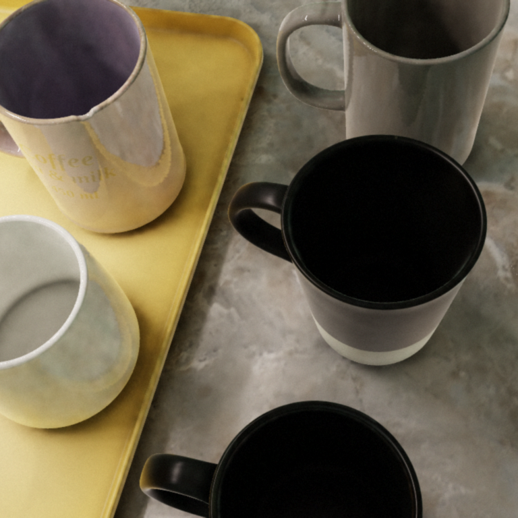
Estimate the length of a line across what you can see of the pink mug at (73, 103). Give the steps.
Real size ~ 13.7 cm
Opposite edges: (9, 14), (155, 217)
Size in pixels = sqrt((155 - 9)**2 + (217 - 14)**2) = 250 px
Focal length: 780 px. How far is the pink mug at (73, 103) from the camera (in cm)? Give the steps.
Distance = focal length * real size / size in pixels = 780 * 13.7 / 250 = 42.7 cm
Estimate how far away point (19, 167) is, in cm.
50.9
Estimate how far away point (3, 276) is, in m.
0.432
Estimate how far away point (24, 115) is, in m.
0.443
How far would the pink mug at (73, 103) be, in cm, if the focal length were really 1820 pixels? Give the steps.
Distance = focal length * real size / size in pixels = 1820 * 13.7 / 250 = 99.7 cm
